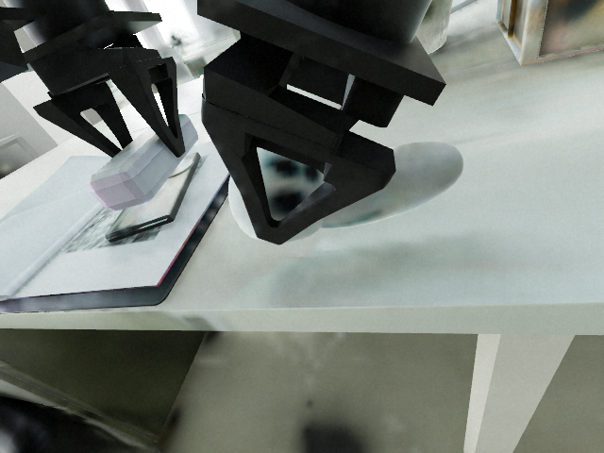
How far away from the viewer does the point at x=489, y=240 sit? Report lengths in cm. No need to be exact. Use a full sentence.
The image puts the point at x=489, y=240 at a depth of 16 centimetres.

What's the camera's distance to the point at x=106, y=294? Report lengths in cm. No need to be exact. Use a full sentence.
The range from the camera to the point at x=106, y=294 is 24 centimetres.

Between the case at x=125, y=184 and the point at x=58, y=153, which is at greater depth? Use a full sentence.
Seen from the camera, of the case at x=125, y=184 and the point at x=58, y=153 the further one is the point at x=58, y=153.

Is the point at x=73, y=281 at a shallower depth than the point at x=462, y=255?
No

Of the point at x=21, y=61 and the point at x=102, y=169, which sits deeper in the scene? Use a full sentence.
Of the pair the point at x=21, y=61 and the point at x=102, y=169, the one farther out is the point at x=102, y=169.

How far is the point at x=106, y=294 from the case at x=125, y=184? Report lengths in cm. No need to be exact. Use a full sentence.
Taking depth into account, the point at x=106, y=294 and the case at x=125, y=184 are 10 centimetres apart.

